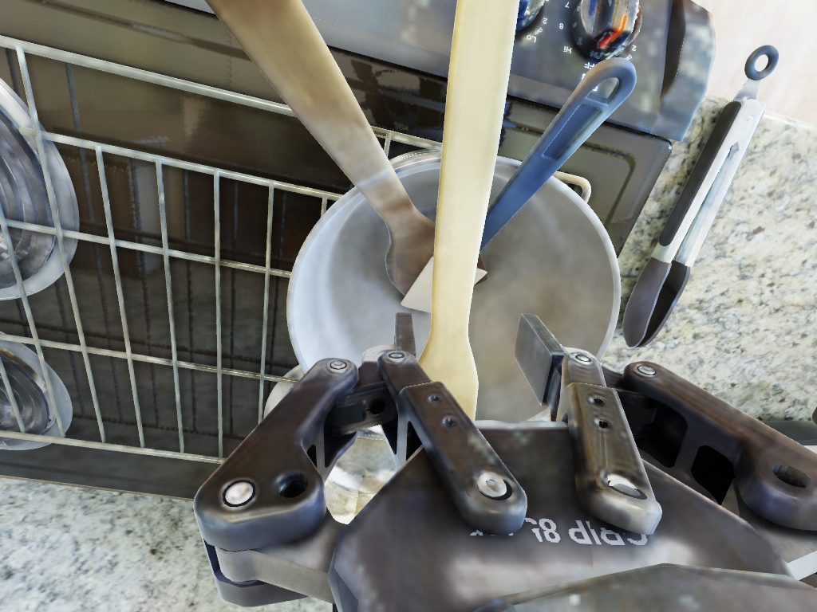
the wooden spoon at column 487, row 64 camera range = 160 mm.
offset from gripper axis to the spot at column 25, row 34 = Left: 296 mm, up: 150 mm.
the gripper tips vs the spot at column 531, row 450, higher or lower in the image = Higher.
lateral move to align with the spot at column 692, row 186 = Right: 229 mm.
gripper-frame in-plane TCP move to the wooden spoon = Right: 9 mm, up: 108 mm.
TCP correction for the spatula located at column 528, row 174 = Right: 33 mm, up: 64 mm.
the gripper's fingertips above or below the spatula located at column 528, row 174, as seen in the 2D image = Below.
